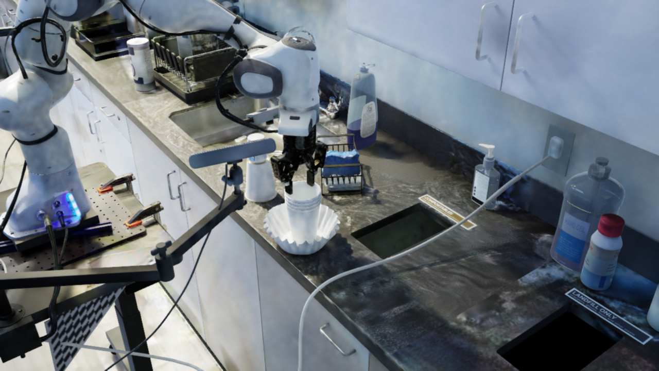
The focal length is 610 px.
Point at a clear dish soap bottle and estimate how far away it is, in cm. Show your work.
Location: (357, 125)
Edges: (362, 71), (362, 149)
Span in the image = 149 - 71 = 78 px
Physical span ≈ 24.1 cm
Distance = focal length * physical span / span in the image = 610 * 24.1 / 78 = 188.5 cm
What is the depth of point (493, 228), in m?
1.53
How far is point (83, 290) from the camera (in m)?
1.43
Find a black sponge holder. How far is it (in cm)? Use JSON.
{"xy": [329, 166], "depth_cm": 161.6}
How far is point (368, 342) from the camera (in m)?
1.23
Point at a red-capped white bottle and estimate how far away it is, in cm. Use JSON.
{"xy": [605, 261], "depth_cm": 128.6}
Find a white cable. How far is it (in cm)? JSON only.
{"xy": [554, 145], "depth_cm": 144.9}
